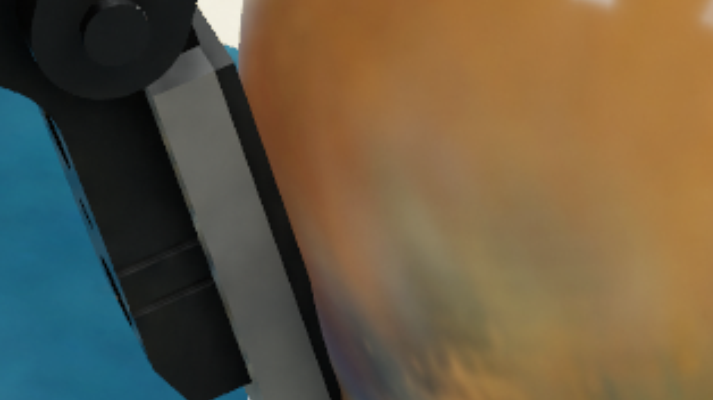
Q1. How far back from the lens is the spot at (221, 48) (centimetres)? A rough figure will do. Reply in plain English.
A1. I'd say 27 cm.

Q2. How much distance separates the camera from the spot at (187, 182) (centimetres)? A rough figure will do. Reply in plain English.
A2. I'd estimate 27 cm.

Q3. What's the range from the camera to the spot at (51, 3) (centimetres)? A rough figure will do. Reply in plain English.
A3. I'd say 26 cm.

